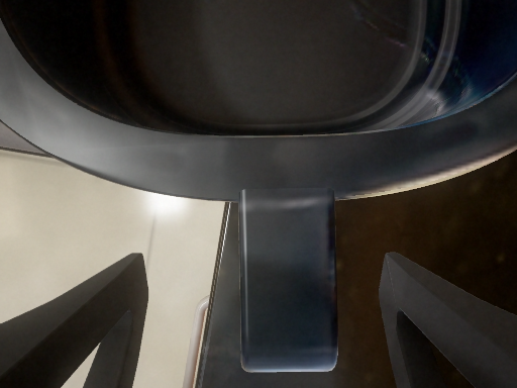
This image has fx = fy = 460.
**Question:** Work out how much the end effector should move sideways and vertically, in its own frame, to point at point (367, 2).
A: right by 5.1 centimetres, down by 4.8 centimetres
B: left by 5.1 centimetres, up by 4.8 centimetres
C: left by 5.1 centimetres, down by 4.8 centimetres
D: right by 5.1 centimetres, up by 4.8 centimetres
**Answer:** D

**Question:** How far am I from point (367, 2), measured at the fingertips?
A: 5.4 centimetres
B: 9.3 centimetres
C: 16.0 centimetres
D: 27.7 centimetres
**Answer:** C

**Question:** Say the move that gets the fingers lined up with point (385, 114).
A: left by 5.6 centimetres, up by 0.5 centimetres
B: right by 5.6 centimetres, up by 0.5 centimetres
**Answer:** B

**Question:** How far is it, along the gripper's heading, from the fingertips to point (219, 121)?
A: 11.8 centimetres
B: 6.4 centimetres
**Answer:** A

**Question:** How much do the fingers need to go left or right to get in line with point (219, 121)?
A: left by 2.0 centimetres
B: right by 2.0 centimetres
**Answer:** A

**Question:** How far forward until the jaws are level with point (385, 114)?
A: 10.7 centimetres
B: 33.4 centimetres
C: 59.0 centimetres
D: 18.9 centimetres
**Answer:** A

